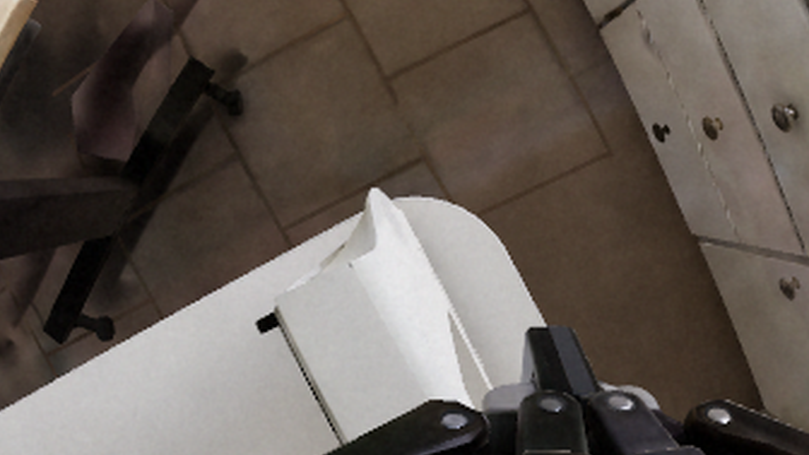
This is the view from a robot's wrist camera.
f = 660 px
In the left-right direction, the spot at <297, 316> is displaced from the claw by 2.7 inches to the left.
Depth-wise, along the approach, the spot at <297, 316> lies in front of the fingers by 1.2 inches.
